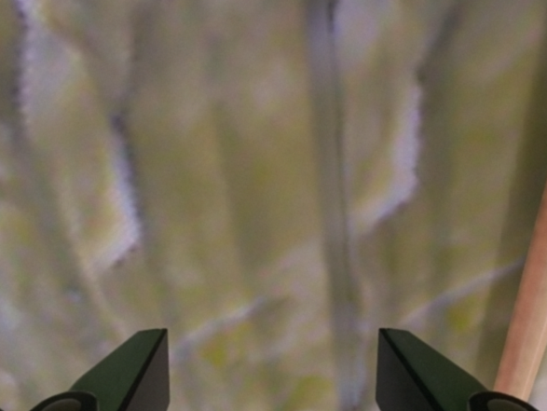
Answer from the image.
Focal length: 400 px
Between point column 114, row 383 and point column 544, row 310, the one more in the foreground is point column 114, row 383.
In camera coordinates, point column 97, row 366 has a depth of 7.8 cm.
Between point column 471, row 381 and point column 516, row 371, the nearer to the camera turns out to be point column 471, row 381.
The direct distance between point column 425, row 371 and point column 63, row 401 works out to 6.4 cm.
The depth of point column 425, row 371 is 7.8 cm.
